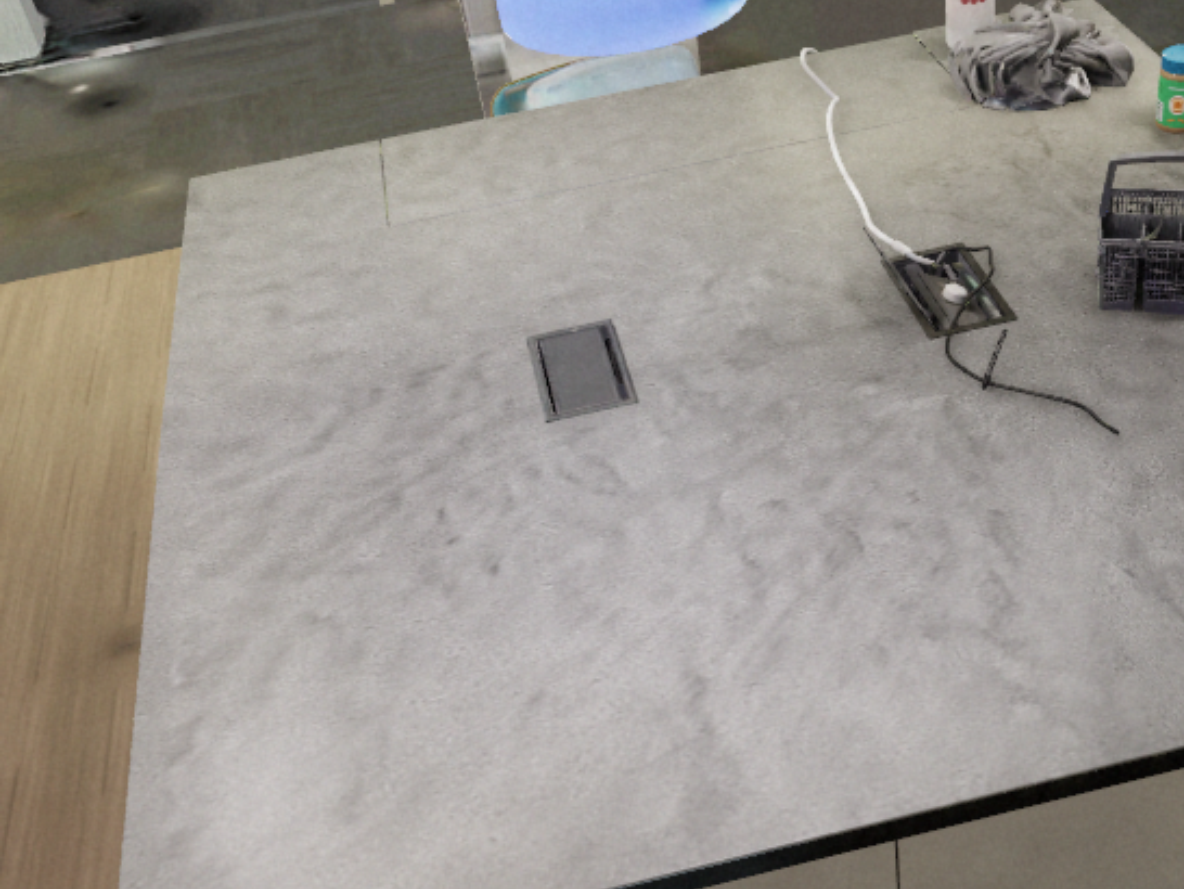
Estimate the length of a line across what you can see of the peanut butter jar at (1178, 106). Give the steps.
Real size ~ 10.1 cm
Edges: (1176, 134), (1182, 76)
Size in pixels = sqrt((1182 - 1176)**2 + (134 - 76)**2) = 58 px
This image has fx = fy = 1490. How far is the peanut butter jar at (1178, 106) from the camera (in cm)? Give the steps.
Depth = focal length * real size / size in pixels = 1490 * 10.1 / 58 = 259.5 cm
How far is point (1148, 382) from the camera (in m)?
2.009
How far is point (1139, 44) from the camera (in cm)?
280.7
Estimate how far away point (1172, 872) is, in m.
2.331
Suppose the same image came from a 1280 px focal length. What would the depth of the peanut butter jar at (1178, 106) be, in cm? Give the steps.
Depth = focal length * real size / size in pixels = 1280 * 10.1 / 58 = 222.9 cm
